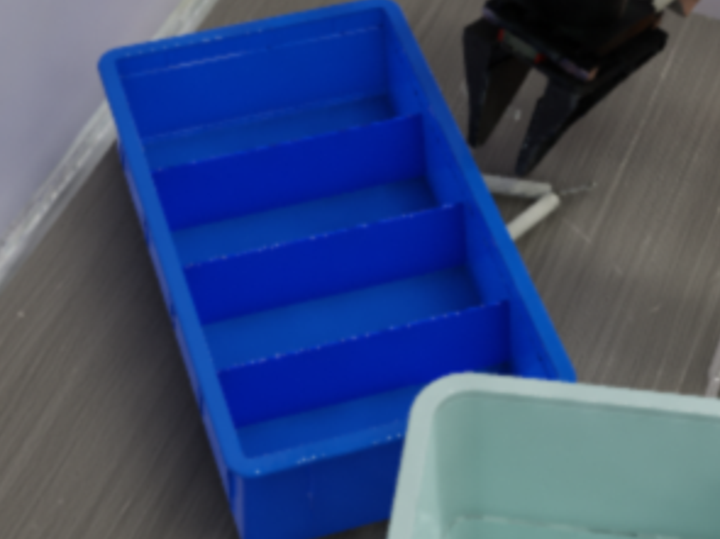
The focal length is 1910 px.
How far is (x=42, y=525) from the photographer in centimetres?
108.8

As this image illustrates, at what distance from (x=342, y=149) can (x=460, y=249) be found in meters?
0.10

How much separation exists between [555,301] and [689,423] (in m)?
0.25

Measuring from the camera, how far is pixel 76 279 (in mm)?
1210

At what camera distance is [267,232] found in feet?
4.02

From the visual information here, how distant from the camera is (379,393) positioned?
1137mm

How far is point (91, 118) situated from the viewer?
1343 mm

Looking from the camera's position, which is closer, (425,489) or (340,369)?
(425,489)

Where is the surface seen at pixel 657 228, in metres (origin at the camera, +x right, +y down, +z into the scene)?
(0.193, -0.027, 1.232)

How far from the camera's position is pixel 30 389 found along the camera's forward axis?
3.782 feet

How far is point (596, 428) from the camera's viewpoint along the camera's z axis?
96.7cm

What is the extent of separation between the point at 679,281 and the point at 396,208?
18.8cm

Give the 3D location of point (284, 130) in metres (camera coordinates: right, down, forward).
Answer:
(-0.050, -0.093, 1.286)

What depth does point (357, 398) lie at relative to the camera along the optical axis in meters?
1.13

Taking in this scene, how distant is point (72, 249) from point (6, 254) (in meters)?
0.07
